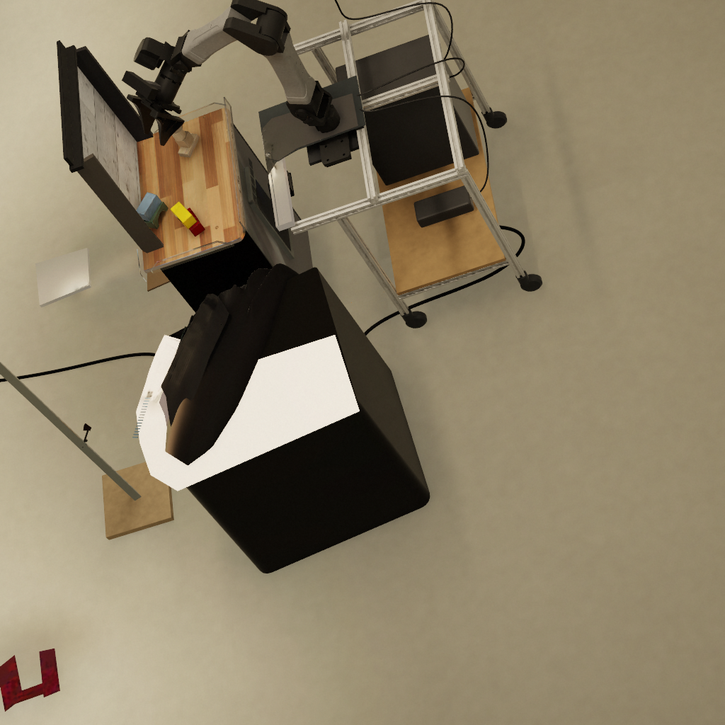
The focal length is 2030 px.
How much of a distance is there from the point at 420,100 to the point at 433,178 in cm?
32.1

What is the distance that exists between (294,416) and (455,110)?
3.004ft

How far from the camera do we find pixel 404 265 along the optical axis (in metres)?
4.918

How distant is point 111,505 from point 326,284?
0.887 m

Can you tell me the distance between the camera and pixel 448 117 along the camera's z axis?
15.102 ft

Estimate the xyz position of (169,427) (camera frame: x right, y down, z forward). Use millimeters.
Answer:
(-428, 145, 4509)

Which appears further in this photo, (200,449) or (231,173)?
(231,173)

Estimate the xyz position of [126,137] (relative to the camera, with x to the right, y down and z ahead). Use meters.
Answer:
(-0.565, -0.538, 4.860)

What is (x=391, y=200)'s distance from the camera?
4582 mm

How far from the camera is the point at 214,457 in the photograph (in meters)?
4.444

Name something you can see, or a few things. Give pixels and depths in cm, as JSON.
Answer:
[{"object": "black jacket", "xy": [198, 415], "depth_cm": 448.3}, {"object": "bin", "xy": [289, 497], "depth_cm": 459.0}]

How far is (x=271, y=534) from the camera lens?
4.696 meters

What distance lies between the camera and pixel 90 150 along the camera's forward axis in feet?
15.060

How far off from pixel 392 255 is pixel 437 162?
0.262 meters

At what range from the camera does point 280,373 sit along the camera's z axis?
14.732 ft

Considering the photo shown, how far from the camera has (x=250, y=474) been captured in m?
4.477
